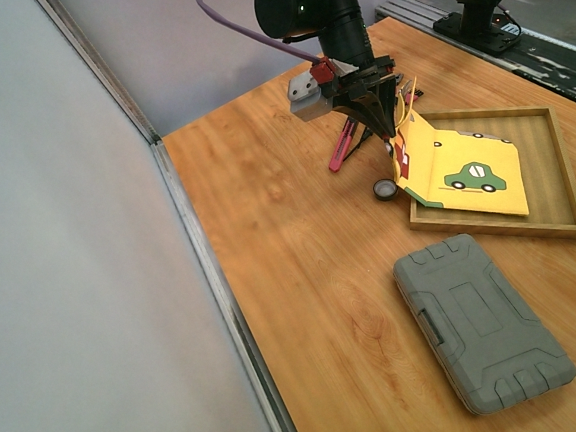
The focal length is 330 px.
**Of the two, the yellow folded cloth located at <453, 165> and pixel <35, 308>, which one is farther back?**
yellow folded cloth located at <453, 165>

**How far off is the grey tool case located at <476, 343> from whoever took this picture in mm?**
378

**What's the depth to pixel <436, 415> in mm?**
390

